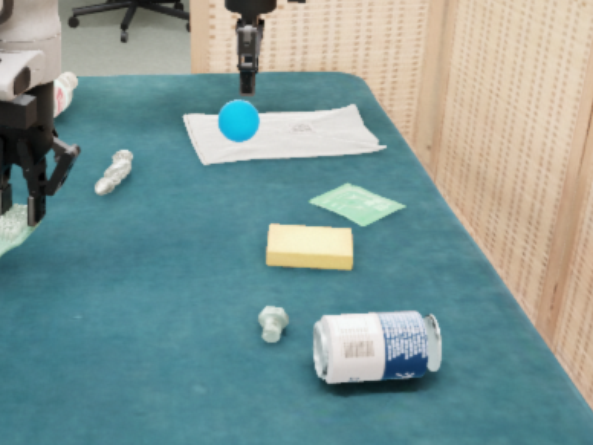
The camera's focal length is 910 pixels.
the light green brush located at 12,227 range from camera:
38.2 inches
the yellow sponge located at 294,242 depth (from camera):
42.1 inches
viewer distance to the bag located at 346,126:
56.4 inches
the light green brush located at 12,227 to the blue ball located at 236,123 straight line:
17.6 inches
